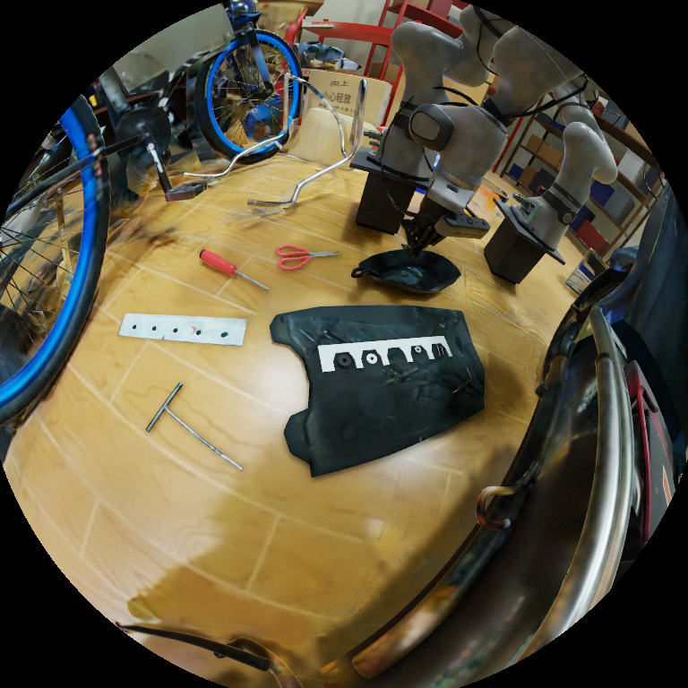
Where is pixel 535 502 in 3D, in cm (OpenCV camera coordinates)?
(15.3, 12.7, 13.0)

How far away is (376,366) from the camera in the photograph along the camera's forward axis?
1.426ft

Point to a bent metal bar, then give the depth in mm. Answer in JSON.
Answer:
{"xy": [364, 82], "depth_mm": 452}

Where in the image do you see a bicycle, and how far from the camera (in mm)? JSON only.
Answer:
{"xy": [154, 133], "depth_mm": 322}

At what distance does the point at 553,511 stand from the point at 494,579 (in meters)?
0.06

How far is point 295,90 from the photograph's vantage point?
72.3 centimetres

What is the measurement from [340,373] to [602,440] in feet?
1.21

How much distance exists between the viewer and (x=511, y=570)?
0.293 ft

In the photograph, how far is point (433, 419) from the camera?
1.305ft

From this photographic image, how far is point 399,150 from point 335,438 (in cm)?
61.4

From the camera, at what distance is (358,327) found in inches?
18.57

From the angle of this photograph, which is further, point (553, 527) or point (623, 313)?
point (623, 313)

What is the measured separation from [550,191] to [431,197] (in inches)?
19.75

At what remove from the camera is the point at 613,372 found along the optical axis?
101 millimetres

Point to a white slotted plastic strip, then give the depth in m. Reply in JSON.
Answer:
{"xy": [326, 366], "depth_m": 0.411}

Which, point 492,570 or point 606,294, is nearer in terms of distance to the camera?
point 492,570

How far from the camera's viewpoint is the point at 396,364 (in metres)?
0.45

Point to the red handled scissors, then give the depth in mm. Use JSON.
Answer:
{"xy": [296, 267], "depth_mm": 530}

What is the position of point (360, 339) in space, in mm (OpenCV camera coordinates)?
(30, -9, 458)

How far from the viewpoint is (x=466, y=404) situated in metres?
0.42

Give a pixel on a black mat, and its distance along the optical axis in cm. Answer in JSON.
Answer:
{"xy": [388, 422], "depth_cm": 38.5}

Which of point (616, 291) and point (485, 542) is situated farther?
point (616, 291)

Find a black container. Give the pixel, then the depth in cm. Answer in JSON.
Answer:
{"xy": [422, 274], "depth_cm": 61.4}
